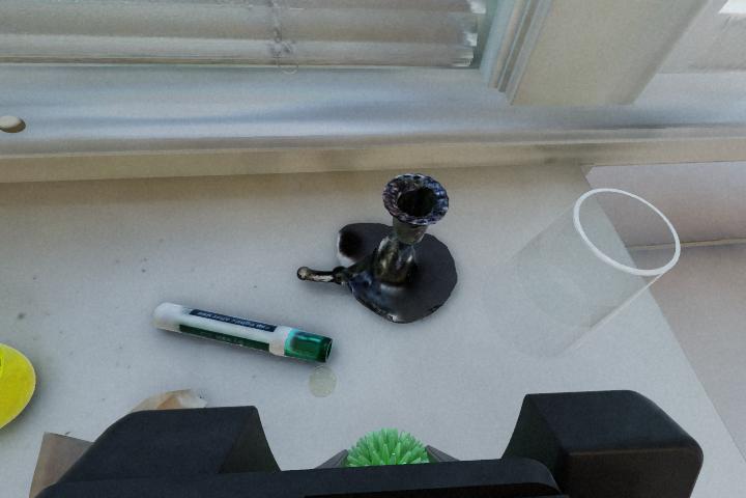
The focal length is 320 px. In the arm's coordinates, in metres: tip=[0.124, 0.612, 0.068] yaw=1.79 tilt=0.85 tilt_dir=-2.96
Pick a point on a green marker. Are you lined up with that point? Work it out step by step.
Green marker: pixel (267, 342)
Going straight down, the gripper lands at: (379, 453)
Error right in the picture ≈ -0.074 m
Error up in the picture ≈ 0.066 m
Picture right, in the arm's axes = (cos(yaw), sin(yaw)) = (cos(1.79), sin(1.79)) = (-0.217, 0.976)
Picture up, in the arm's axes = (-sin(yaw), cos(yaw)) = (-0.976, -0.217)
Move = error right · picture right + error up · picture up = -0.074 · (-0.217, 0.976) + 0.066 · (-0.976, -0.217) = (-0.048, -0.087) m
Goal = tip + move = (0.124, 0.612) + (-0.048, -0.087) = (0.076, 0.525) m
Length of the move = √((-0.048)² + (-0.087)²) = 0.099 m
Lined up (within 0.02 m)? 0.099 ≥ 0.02, so no
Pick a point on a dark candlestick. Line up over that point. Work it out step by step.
Dark candlestick: pixel (418, 261)
Going straight down, the gripper lands at: (379, 453)
Error right in the picture ≈ 0.032 m
Error up in the picture ≈ 0.128 m
Picture right, in the arm's axes = (cos(yaw), sin(yaw)) = (cos(1.79), sin(1.79)) = (-0.217, 0.976)
Picture up, in the arm's axes = (-sin(yaw), cos(yaw)) = (-0.976, -0.217)
Move = error right · picture right + error up · picture up = 0.032 · (-0.217, 0.976) + 0.128 · (-0.976, -0.217) = (-0.132, 0.003) m
Goal = tip + move = (0.124, 0.612) + (-0.132, 0.003) = (-0.008, 0.615) m
Length of the move = √((-0.132)² + 0.003²) = 0.132 m
Lined up before moving (within 0.02 m)? 0.132 ≥ 0.02, so no
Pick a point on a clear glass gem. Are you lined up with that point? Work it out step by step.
Clear glass gem: pixel (326, 381)
Going straight down, the gripper lands at: (379, 453)
Error right in the picture ≈ -0.035 m
Error up in the picture ≈ 0.042 m
Picture right, in the arm's axes = (cos(yaw), sin(yaw)) = (cos(1.79), sin(1.79)) = (-0.217, 0.976)
Picture up, in the arm's axes = (-sin(yaw), cos(yaw)) = (-0.976, -0.217)
Move = error right · picture right + error up · picture up = -0.035 · (-0.217, 0.976) + 0.042 · (-0.976, -0.217) = (-0.033, -0.043) m
Goal = tip + move = (0.124, 0.612) + (-0.033, -0.043) = (0.091, 0.569) m
Length of the move = √((-0.033)² + (-0.043)²) = 0.054 m
Lined up (within 0.02 m)? 0.054 ≥ 0.02, so no
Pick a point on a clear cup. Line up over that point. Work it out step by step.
Clear cup: pixel (594, 287)
Going straight down, the gripper lands at: (379, 453)
Error right in the picture ≈ 0.112 m
Error up in the picture ≈ 0.070 m
Picture right, in the arm's axes = (cos(yaw), sin(yaw)) = (cos(1.79), sin(1.79)) = (-0.217, 0.976)
Picture up, in the arm's axes = (-sin(yaw), cos(yaw)) = (-0.976, -0.217)
Move = error right · picture right + error up · picture up = 0.112 · (-0.217, 0.976) + 0.070 · (-0.976, -0.217) = (-0.093, 0.094) m
Goal = tip + move = (0.124, 0.612) + (-0.093, 0.094) = (0.031, 0.706) m
Length of the move = √((-0.093)² + 0.094²) = 0.132 m
Lined up before moving (within 0.02 m)? 0.132 ≥ 0.02, so no
